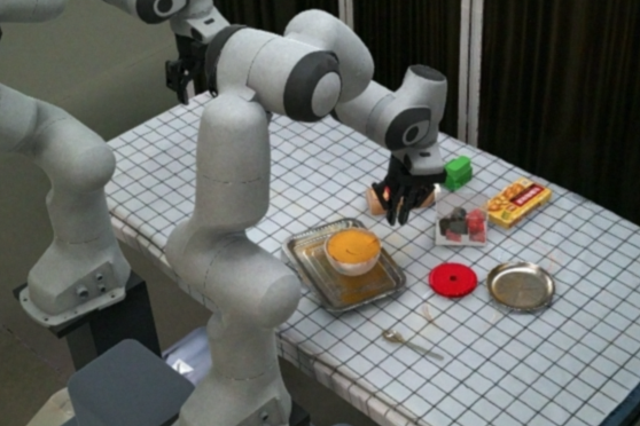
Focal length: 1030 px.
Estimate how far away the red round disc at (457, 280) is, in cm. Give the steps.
Physical size ≈ 9.7 cm
Opposite edges: (429, 280), (477, 280)
Apparent size = 477 - 429 = 48 px
Distance = focal length × physical size / apparent size = 1030 × 9.7 / 48 = 208.1 cm
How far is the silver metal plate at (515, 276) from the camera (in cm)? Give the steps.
Physical size ≈ 13.9 cm
Opposite edges: (486, 285), (555, 285)
Apparent size = 555 - 486 = 69 px
Distance = focal length × physical size / apparent size = 1030 × 13.9 / 69 = 207.5 cm
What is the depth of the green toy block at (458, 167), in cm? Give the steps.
Physical size ≈ 8.3 cm
Opposite edges: (453, 191), (461, 155)
Apparent size = √((461 - 453)² + (191 - 155)²) = 37 px
Distance = focal length × physical size / apparent size = 1030 × 8.3 / 37 = 231.1 cm
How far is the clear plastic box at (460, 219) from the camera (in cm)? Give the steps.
Physical size ≈ 10.9 cm
Opposite edges: (460, 244), (462, 193)
Apparent size = √((462 - 460)² + (244 - 193)²) = 51 px
Distance = focal length × physical size / apparent size = 1030 × 10.9 / 51 = 220.1 cm
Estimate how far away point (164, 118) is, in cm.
258.4
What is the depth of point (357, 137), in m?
2.497
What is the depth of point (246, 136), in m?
1.445
